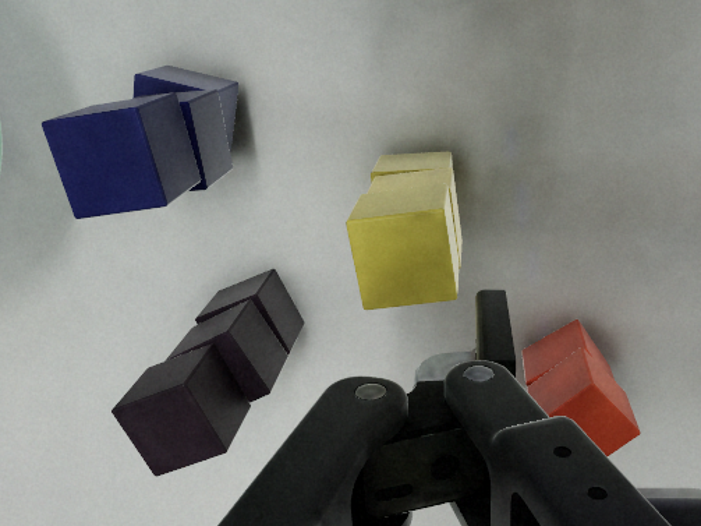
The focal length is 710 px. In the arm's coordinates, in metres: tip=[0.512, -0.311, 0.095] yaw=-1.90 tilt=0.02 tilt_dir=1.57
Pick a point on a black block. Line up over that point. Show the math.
Black block: at (276, 307)
Spot straight below the gripper: (564, 205)
Offset right in the picture ≈ -0.104 m
Offset up in the picture ≈ -0.033 m
Picture right, in the arm's axes = (cos(yaw), sin(yaw)) = (cos(-1.90), sin(-1.90)) = (-0.323, -0.946)
Picture up, in the arm's axes = (-sin(yaw), cos(yaw)) = (0.946, -0.323)
Move = offset right × picture right + offset up × picture up = -0.104 × (-0.323, -0.946) + (-0.033) × (0.946, -0.323) = (0.002, 0.109) m
New position = tip + move = (0.512, -0.311) + (0.002, 0.109) = (0.514, -0.202) m
Distance to move = √(0.002² + 0.109²) = 0.109 m
Lined up to begin with (within 0.02 m)? 0.109 ≥ 0.02, so no
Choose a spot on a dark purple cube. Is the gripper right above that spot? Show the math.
Dark purple cube: at (250, 366)
Spot straight below the gripper: (564, 205)
Offset right in the picture ≈ -0.104 m
Offset up in the picture ≈ -0.038 m
Picture right, in the arm's axes = (cos(yaw), sin(yaw)) = (cos(-1.90), sin(-1.90)) = (-0.323, -0.946)
Picture up, in the arm's axes = (-sin(yaw), cos(yaw)) = (0.946, -0.323)
Move = offset right × picture right + offset up × picture up = -0.104 × (-0.323, -0.946) + (-0.038) × (0.946, -0.323) = (-0.002, 0.111) m
New position = tip + move = (0.512, -0.311) + (-0.002, 0.111) = (0.510, -0.200) m
Distance to move = √((-0.002)² + 0.111²) = 0.111 m
Lined up (within 0.02 m)? 0.111 ≥ 0.02, so no
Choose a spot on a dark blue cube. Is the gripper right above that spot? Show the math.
Dark blue cube: at (197, 108)
Spot straight below the gripper: (564, 205)
Offset right in the picture ≈ -0.111 m
Offset up in the picture ≈ 0.043 m
Picture right, in the arm's axes = (cos(yaw), sin(yaw)) = (cos(-1.90), sin(-1.90)) = (-0.323, -0.946)
Picture up, in the arm's axes = (-sin(yaw), cos(yaw)) = (0.946, -0.323)
Move = offset right × picture right + offset up × picture up = -0.111 × (-0.323, -0.946) + 0.043 × (0.946, -0.323) = (0.077, 0.091) m
New position = tip + move = (0.512, -0.311) + (0.077, 0.091) = (0.589, -0.220) m
Distance to move = √(0.077² + 0.091²) = 0.119 m
Lined up (within 0.02 m)? 0.119 ≥ 0.02, so no
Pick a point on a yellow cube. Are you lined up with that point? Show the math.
Yellow cube: at (392, 223)
Spot straight below the gripper: (564, 205)
Offset right in the picture ≈ -0.053 m
Offset up in the picture ≈ 0.019 m (measured parallel to the ground, though from here the point appears below the landing spot)
Picture right, in the arm's axes = (cos(yaw), sin(yaw)) = (cos(-1.90), sin(-1.90)) = (-0.323, -0.946)
Picture up, in the arm's axes = (-sin(yaw), cos(yaw)) = (0.946, -0.323)
Move = offset right × picture right + offset up × picture up = -0.053 × (-0.323, -0.946) + 0.019 × (0.946, -0.323) = (0.035, 0.044) m
New position = tip + move = (0.512, -0.311) + (0.035, 0.044) = (0.547, -0.267) m
Distance to move = √(0.035² + 0.044²) = 0.056 m
Lined up (within 0.02 m)? 0.056 ≥ 0.02, so no
